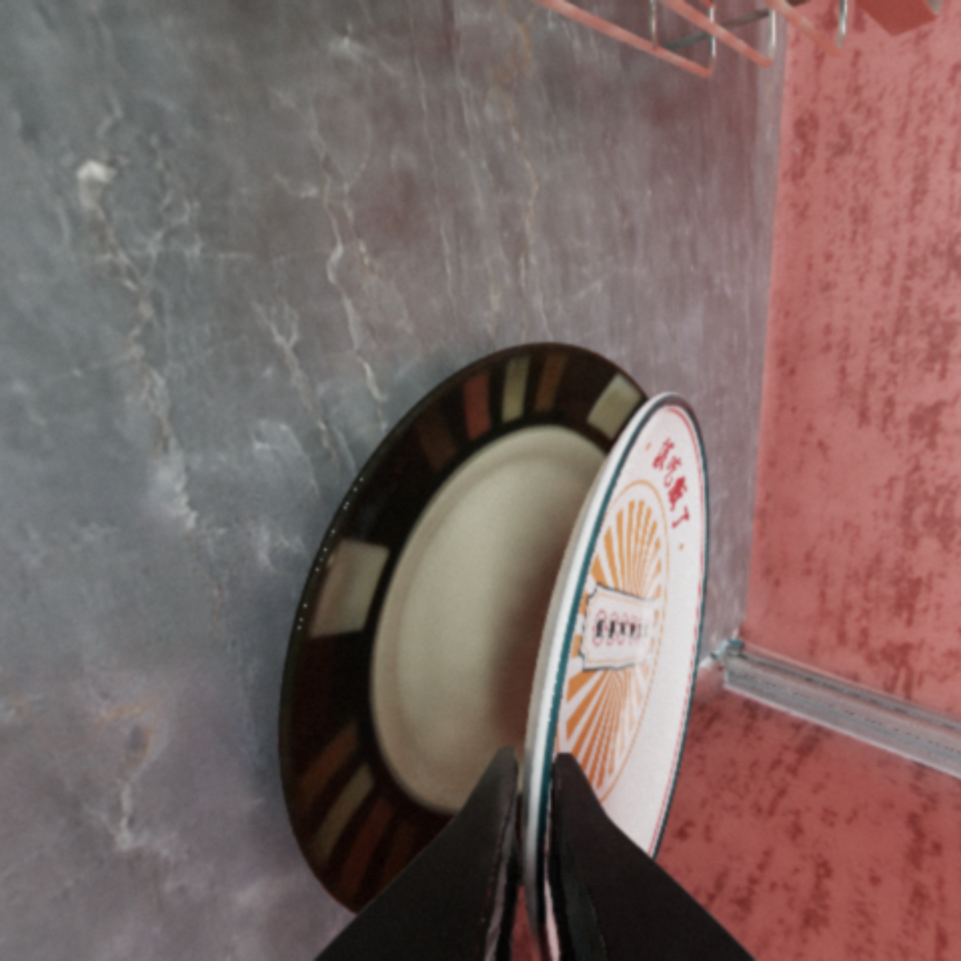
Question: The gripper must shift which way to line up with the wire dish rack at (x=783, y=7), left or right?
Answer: Right

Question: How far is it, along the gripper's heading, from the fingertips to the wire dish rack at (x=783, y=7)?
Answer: ~9.0 centimeters

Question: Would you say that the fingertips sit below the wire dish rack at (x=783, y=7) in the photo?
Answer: Yes

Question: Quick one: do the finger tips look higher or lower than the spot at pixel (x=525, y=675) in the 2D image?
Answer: Lower

